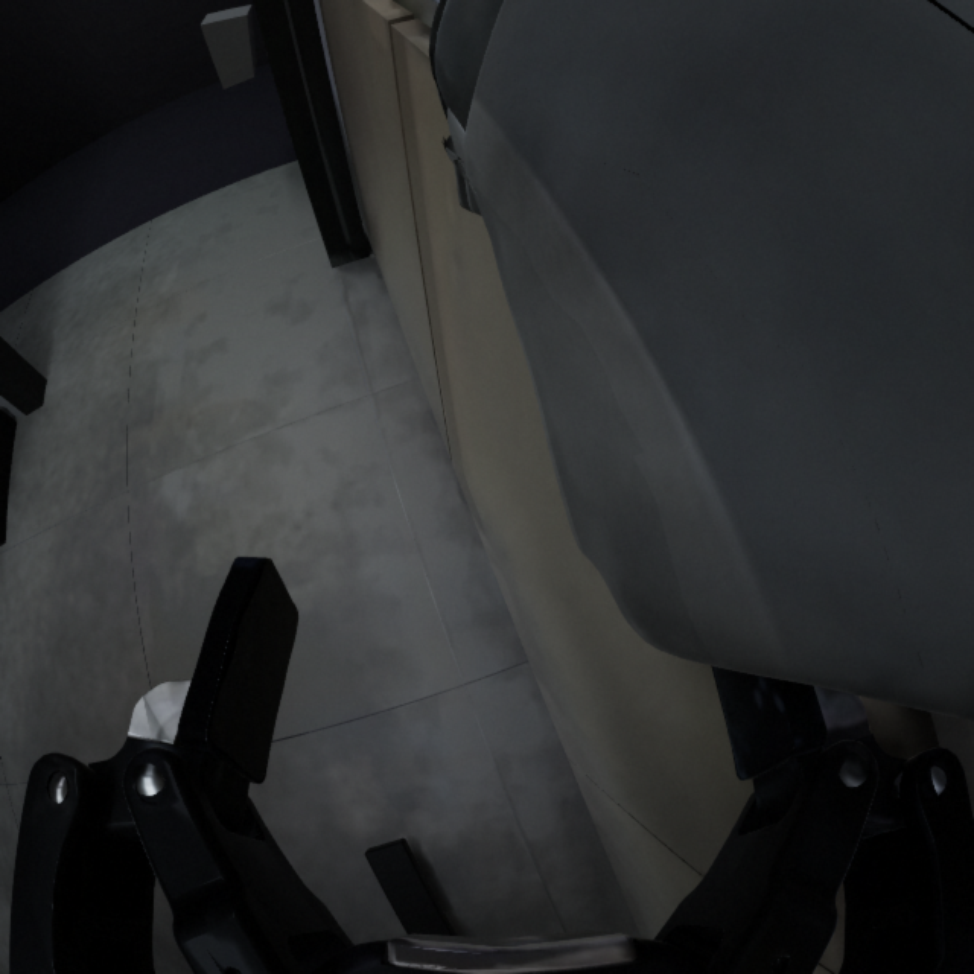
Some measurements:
**Question:** Estimate depth: point [618, 636]. Round it.
**Answer:** 24cm

**Question:** Do you know how far the fingertips are from point [492, 6]? Round it.
**Answer:** 11cm

**Question:** Quick one: lateral offset from the jaws to point [618, 636]? Round it.
**Answer:** right by 6cm

**Question:** Robot, is point [501, 477] under 40cm from your finger tips? Yes or no?
**Answer:** yes

